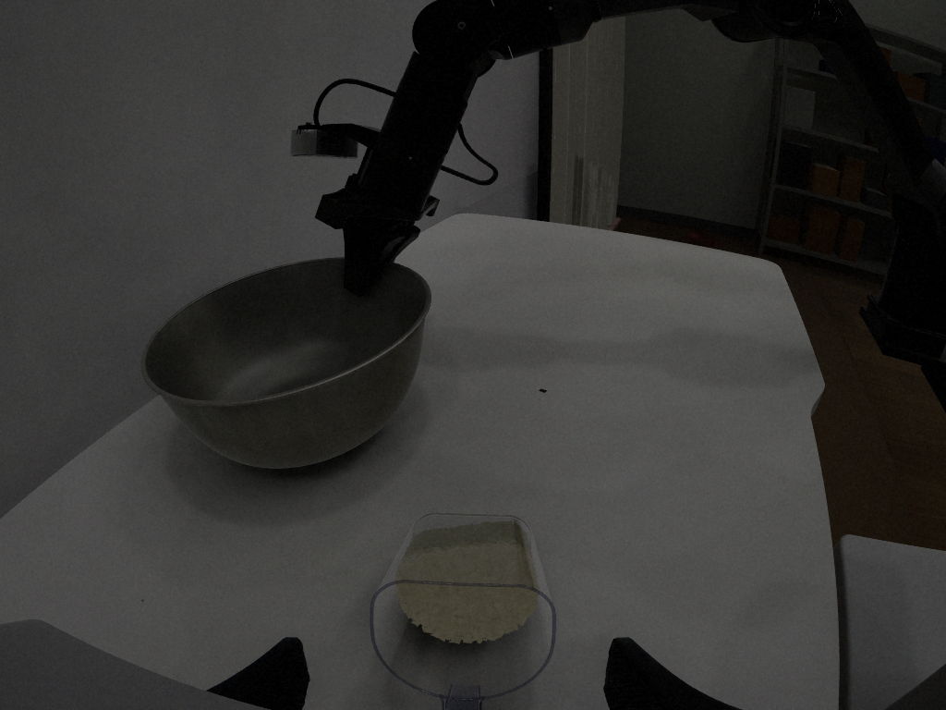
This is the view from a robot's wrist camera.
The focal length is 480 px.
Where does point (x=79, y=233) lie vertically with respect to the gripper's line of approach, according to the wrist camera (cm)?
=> 19 up
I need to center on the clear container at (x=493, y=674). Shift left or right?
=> right
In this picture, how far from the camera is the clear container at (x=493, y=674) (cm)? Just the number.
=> 17
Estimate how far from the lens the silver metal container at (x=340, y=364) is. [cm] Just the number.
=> 42
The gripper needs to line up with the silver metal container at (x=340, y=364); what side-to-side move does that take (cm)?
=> 11 left
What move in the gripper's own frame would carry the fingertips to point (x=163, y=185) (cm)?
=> 28 left / 24 up / 24 forward
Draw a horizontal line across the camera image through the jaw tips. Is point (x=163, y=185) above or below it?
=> above
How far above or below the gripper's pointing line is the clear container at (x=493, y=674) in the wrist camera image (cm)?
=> 4 down
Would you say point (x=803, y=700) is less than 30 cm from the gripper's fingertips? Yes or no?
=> yes
